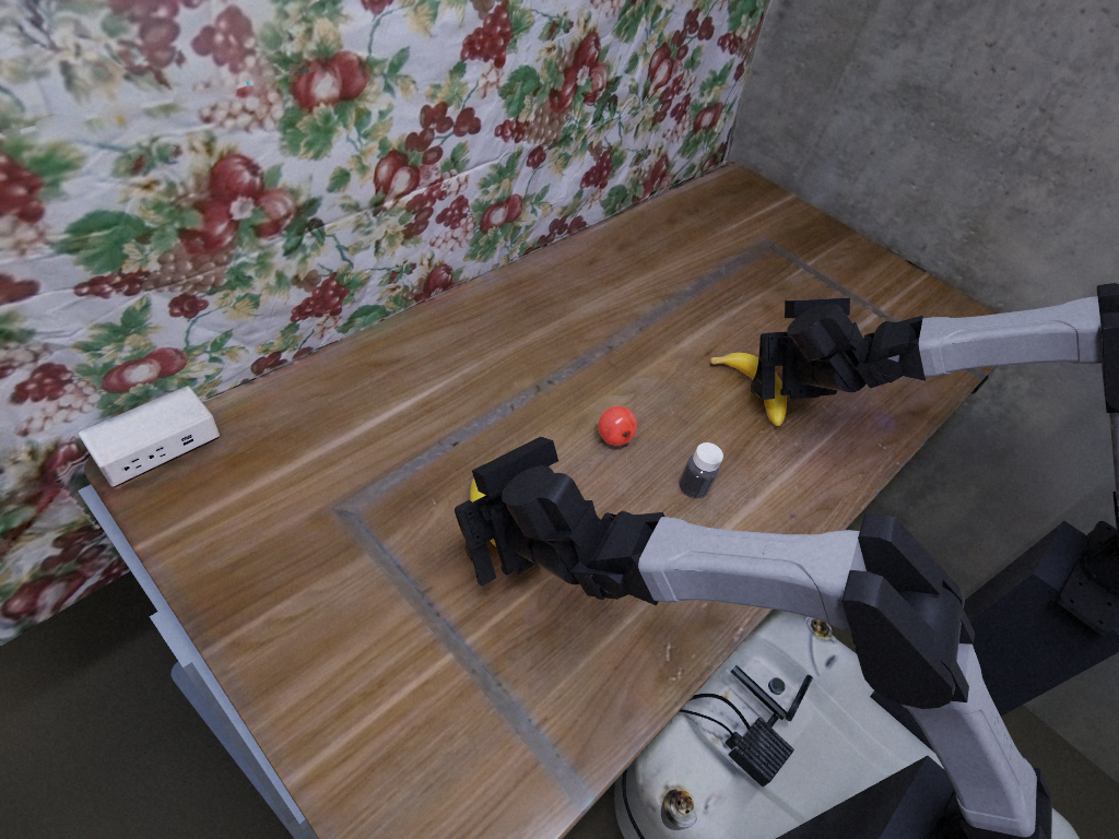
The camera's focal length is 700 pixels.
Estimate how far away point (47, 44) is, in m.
0.593
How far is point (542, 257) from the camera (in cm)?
132.8
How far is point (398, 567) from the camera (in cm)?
86.9
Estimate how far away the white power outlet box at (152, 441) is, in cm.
91.1
